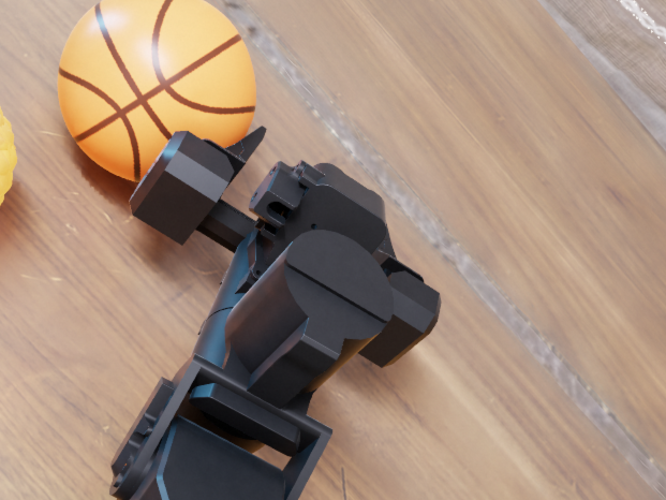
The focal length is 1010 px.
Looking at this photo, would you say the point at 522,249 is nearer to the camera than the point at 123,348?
No.
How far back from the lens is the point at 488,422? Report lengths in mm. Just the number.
711
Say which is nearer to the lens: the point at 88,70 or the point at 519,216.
point at 88,70
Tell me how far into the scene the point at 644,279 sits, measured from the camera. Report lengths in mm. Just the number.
835
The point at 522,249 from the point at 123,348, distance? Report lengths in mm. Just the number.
331
